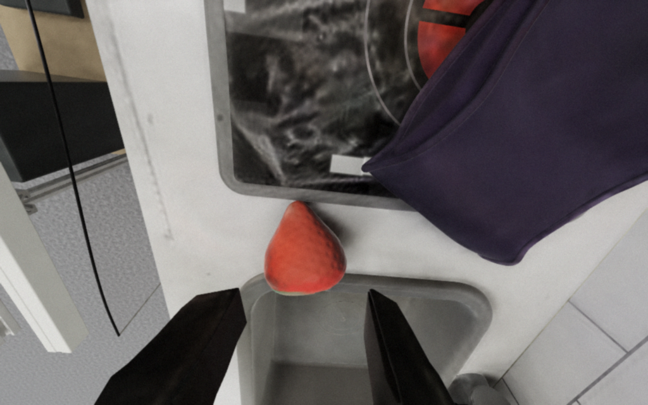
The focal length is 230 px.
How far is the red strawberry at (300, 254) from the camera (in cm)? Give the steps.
Real span ≈ 3.6 cm
Edge pixels: (268, 284), (329, 228)
Apparent span = √((329 - 268)² + (284 - 228)²) = 83 px
Depth = focal length × real span / apparent span = 230 × 3.6 / 83 = 10.0 cm
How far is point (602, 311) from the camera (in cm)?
14.2
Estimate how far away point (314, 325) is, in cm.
26.5
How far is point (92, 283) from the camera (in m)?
0.986
